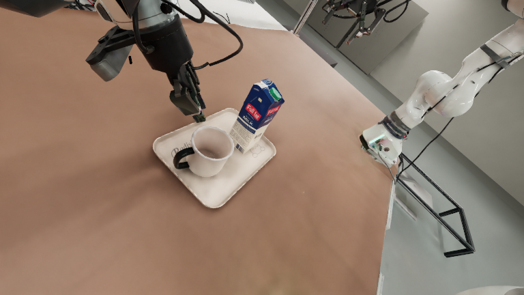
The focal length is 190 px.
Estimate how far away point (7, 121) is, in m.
0.347
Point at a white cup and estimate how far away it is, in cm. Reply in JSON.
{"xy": [208, 140], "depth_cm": 47.9}
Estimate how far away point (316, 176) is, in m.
0.669
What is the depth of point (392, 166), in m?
0.937
